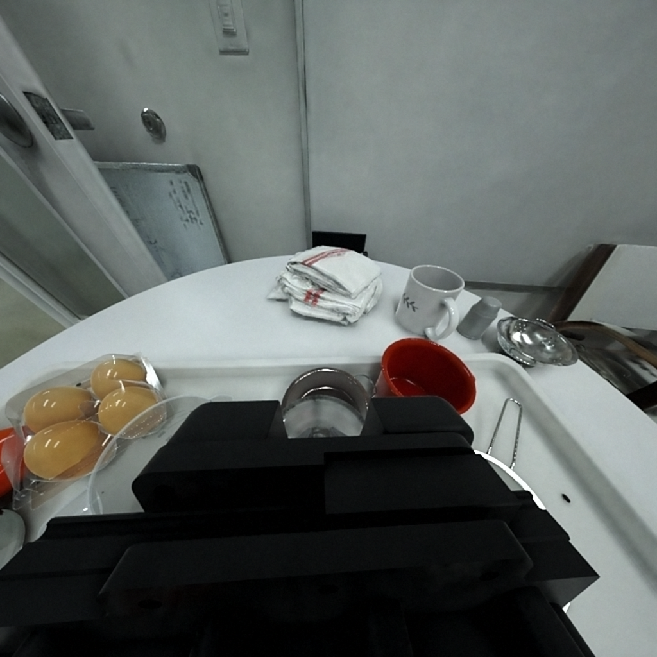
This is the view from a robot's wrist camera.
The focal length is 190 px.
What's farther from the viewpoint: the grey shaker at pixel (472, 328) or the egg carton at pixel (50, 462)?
The grey shaker.
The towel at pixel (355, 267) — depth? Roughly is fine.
37 centimetres.
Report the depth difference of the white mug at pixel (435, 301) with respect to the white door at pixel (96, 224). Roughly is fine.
-15 centimetres.
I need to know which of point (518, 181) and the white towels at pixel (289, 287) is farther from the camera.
Point (518, 181).
